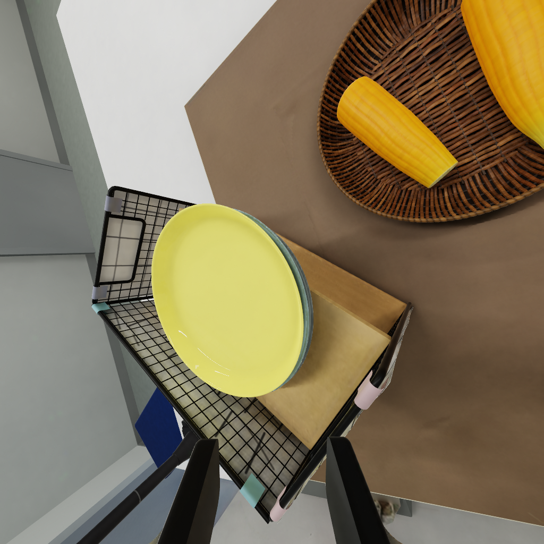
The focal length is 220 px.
Pick the farther one: the yellow plate @ (x=203, y=270) or the spot at pixel (x=338, y=196).

spot at pixel (x=338, y=196)

Depth-wise, how much farther is the spot at pixel (x=245, y=174) than the spot at pixel (x=175, y=283), in centimeters? Digits only.

15.7

Depth reading at the spot at pixel (x=492, y=245), in centimeters? Digits only.

25.5

distance camera the spot at pixel (x=211, y=208)
I need it in centimeters. Digits only.

19.0

Looking at this photo, what's the depth of the spot at pixel (x=341, y=18), in centimeters? Digits only.

30.9

In this picture, how far from the camera is the spot at pixel (x=352, y=141), in centimeters? Digits only.

31.3

